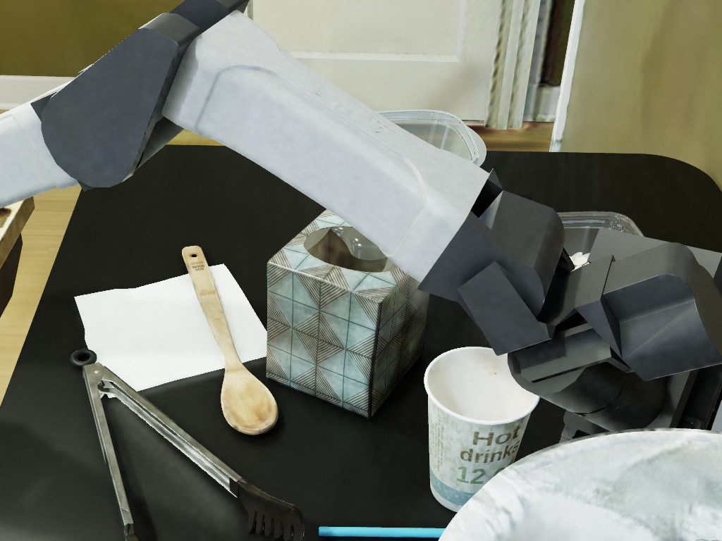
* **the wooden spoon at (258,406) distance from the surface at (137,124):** 38 centimeters
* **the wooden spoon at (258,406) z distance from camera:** 88 centimeters
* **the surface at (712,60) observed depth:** 131 centimeters
